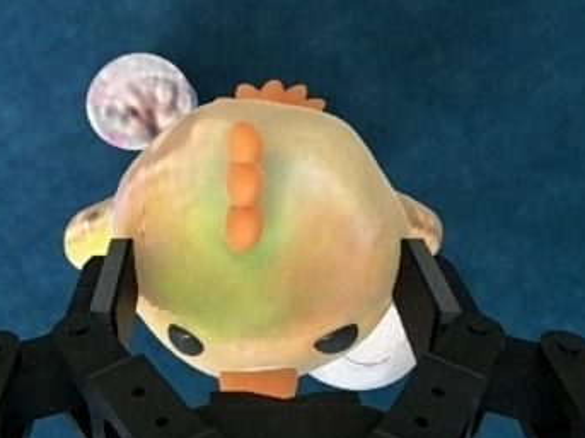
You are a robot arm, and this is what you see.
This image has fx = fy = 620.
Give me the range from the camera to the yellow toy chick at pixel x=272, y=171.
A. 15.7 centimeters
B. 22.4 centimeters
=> A. 15.7 centimeters
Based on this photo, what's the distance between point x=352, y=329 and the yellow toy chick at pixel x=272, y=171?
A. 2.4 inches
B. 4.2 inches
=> A. 2.4 inches
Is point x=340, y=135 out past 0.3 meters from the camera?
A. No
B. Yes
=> A. No
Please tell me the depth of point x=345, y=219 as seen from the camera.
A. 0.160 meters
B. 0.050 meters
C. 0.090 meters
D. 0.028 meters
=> A. 0.160 meters
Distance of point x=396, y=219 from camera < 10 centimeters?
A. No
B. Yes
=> A. No
